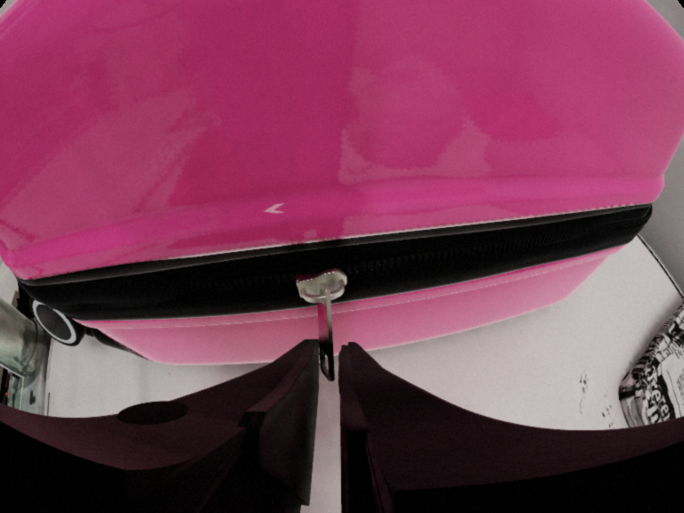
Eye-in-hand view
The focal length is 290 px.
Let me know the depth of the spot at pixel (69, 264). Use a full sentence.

The scene depth at the spot at pixel (69, 264) is 66 mm.

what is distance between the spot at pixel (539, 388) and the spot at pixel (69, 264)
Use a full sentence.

The distance separating the spot at pixel (539, 388) and the spot at pixel (69, 264) is roughly 267 mm.

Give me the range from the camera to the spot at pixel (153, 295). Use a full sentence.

The spot at pixel (153, 295) appears at a camera distance of 81 mm.

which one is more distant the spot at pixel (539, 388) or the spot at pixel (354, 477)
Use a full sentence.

Comparing the spot at pixel (539, 388) with the spot at pixel (354, 477), the object at greater depth is the spot at pixel (539, 388).

